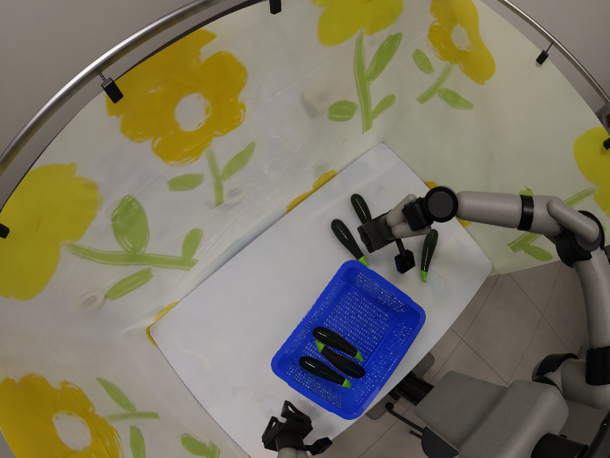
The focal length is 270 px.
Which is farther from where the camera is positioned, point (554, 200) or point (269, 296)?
point (269, 296)

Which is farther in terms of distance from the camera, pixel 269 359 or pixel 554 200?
pixel 269 359

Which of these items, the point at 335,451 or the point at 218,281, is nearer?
the point at 218,281

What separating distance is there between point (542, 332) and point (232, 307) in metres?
2.24

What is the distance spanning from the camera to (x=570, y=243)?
0.926 feet

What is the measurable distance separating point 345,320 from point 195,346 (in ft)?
1.50

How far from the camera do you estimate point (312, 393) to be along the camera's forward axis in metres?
0.59

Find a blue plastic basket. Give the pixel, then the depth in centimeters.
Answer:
(418, 316), 65.8 centimeters

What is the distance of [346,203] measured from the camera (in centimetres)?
85.5

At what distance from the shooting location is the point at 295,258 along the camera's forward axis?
798 mm

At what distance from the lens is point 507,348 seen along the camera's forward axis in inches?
54.21

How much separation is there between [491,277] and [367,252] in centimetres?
133.1

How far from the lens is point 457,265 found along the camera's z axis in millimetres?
804

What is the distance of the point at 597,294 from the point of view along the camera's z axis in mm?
233

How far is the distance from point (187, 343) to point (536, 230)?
905 millimetres

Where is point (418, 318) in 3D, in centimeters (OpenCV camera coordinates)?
(30.8, 24.2, 65.6)

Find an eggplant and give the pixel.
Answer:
(355, 202)

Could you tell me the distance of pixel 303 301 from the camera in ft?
2.50

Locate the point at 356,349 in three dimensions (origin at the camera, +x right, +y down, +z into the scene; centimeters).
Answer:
(14.5, 34.0, 70.0)
